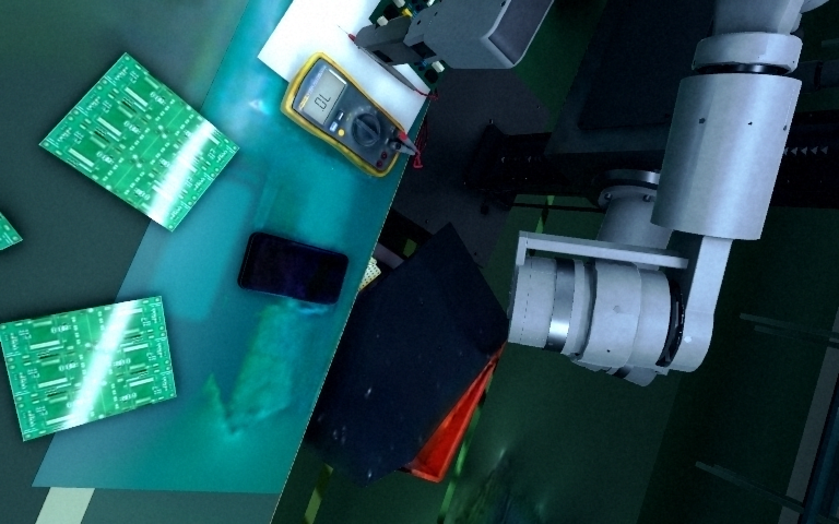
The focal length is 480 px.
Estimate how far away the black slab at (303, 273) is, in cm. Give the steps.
Actual span ~ 14.8 cm
Endpoints: (243, 258), (342, 284)
Apparent span = sqrt((342 - 243)**2 + (284 - 258)**2) = 102 px
Distance = focal length * actual span / apparent span = 480 * 14.8 / 102 = 69.6 cm
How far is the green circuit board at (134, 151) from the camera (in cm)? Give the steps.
Actual span ~ 12.7 cm
Endpoints: (105, 187), (180, 98)
Apparent span = sqrt((180 - 105)**2 + (187 - 98)**2) = 116 px
Distance = focal length * actual span / apparent span = 480 * 12.7 / 116 = 52.6 cm
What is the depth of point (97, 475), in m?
0.558
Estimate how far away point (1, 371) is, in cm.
49.3
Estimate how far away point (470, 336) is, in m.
1.117
